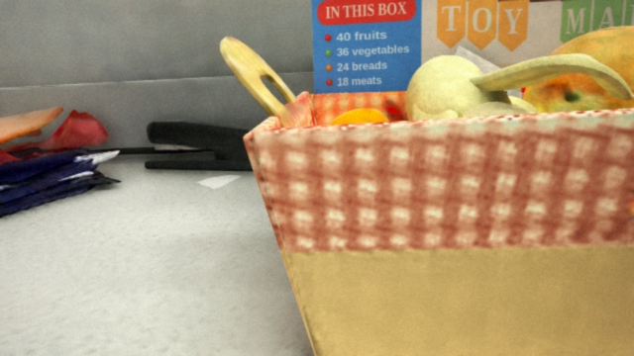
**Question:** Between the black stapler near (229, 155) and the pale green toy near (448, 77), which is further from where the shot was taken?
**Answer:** The black stapler, it's more distant.

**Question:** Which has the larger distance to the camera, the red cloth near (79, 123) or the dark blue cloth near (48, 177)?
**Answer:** Looks like the red cloth.

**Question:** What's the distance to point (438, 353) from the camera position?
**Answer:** Somewhere near 18.5 cm.

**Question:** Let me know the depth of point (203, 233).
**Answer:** 35.6 cm from the camera.

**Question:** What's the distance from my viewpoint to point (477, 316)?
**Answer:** Maybe 17.6 cm.

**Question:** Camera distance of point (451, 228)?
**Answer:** It's roughly 16.0 cm from the lens.

